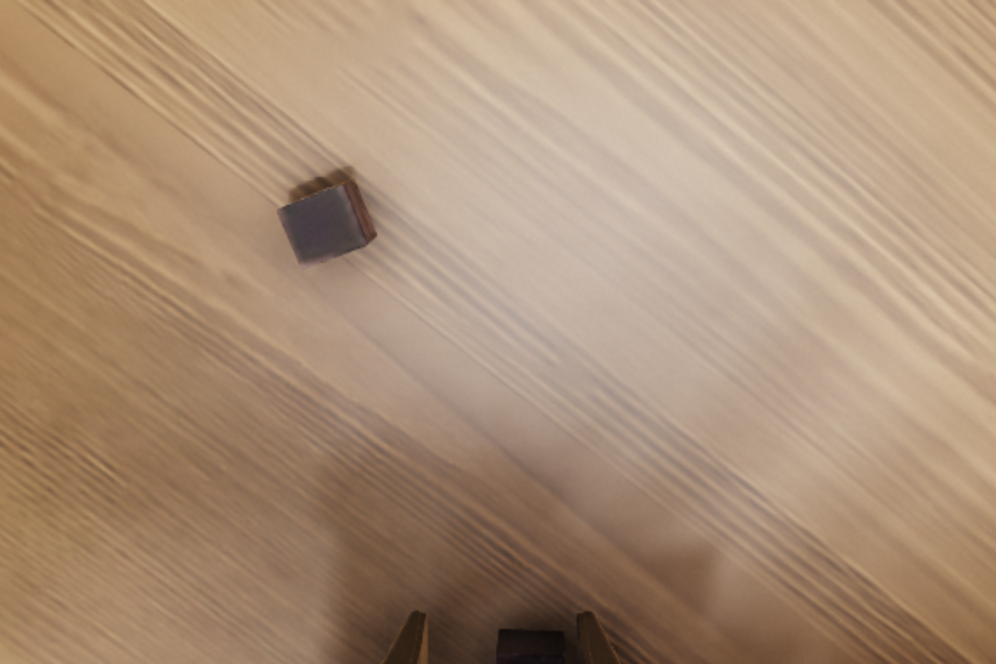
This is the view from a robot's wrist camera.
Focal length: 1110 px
What does the dark block near (341,216) measure across in millimetres? Reply in plain English. -> Just about 14 millimetres.
Along the viewing direction, how far away is the dark block near (341,216) in millimetres? Reply in plain English. -> Looks like 176 millimetres.
